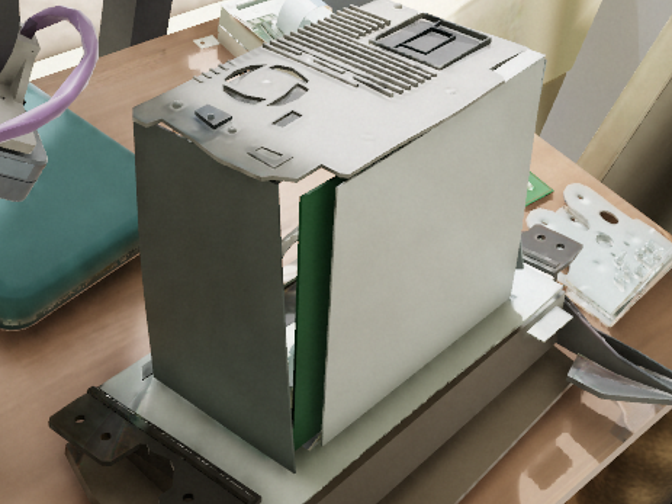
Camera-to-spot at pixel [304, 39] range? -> I'd estimate 59.1 cm.
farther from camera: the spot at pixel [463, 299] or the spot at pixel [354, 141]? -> Farther: the spot at pixel [463, 299]
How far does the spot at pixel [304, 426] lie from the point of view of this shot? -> Roughly 56.9 cm from the viewpoint.
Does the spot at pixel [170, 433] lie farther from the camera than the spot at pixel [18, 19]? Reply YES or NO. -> YES.
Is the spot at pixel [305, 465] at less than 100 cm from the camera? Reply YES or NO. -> YES.
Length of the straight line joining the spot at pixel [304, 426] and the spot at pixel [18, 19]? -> Close to 24.5 cm.
